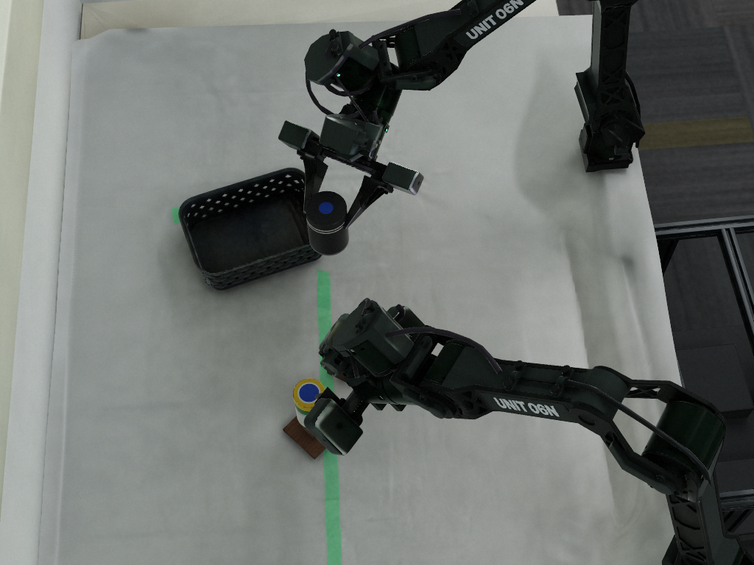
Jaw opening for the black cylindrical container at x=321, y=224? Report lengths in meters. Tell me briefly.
That'd be about 0.05 m.

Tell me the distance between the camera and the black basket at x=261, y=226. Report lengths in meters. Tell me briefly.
That's 1.66 m.

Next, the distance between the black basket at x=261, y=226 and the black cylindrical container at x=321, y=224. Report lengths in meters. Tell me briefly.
Best guess: 0.30 m.

